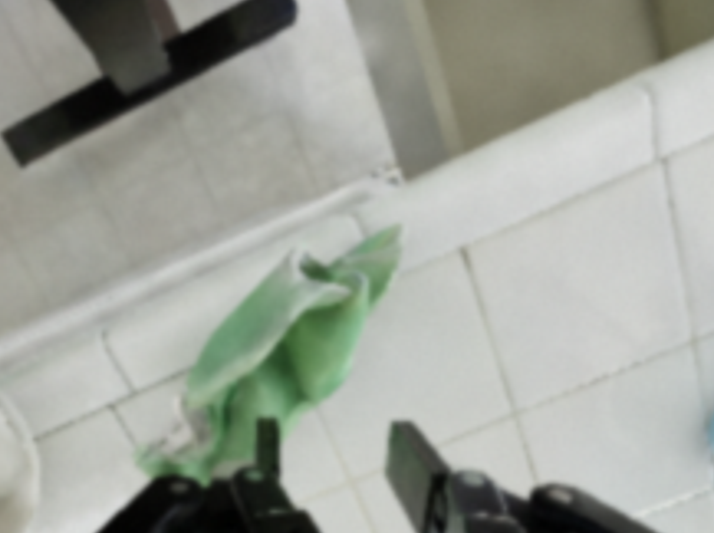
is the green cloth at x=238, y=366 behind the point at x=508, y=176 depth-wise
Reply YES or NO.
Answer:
NO
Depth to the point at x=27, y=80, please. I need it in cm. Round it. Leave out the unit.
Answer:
102
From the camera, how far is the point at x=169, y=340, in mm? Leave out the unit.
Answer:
264
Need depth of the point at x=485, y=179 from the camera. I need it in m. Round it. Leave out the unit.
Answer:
0.30
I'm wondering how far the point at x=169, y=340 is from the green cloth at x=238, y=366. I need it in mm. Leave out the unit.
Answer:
121
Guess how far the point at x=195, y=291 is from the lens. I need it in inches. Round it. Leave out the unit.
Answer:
11
